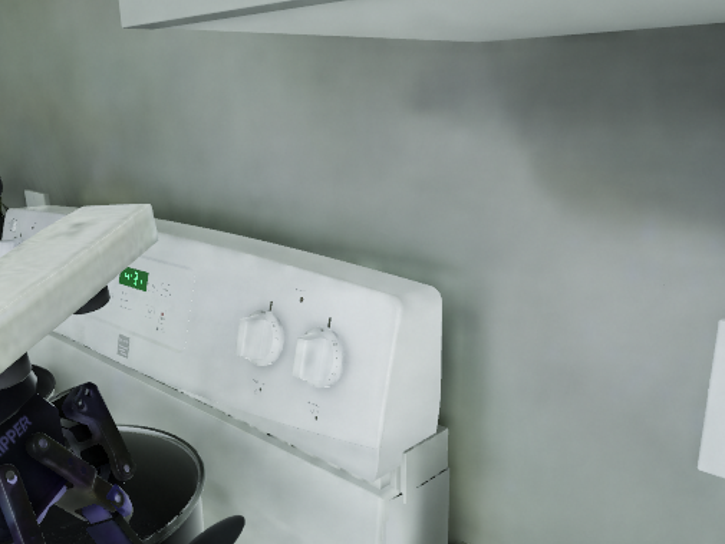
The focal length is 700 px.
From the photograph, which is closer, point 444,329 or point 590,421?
point 590,421

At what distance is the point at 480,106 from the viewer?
1.886 ft

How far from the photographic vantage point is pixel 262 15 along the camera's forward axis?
0.312 m

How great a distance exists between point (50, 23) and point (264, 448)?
71.5 centimetres

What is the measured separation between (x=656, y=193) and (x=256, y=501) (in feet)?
1.516

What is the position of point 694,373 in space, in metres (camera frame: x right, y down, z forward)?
(0.234, 0.073, 0.504)

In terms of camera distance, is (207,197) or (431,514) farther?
(207,197)

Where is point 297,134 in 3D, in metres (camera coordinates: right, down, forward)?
(-0.067, -0.139, 0.716)

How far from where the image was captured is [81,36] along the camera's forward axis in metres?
0.952

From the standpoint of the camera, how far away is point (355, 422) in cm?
56.7

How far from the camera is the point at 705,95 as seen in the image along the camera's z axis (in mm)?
468

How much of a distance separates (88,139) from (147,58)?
0.662ft

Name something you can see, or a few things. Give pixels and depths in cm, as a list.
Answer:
- stove knob (253,333): 61.8 cm

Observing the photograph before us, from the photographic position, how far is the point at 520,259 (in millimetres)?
577

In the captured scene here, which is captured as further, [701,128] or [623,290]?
[623,290]

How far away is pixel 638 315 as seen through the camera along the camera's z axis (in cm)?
52.3

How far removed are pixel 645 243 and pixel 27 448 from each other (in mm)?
420

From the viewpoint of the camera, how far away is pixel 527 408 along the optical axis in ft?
1.966
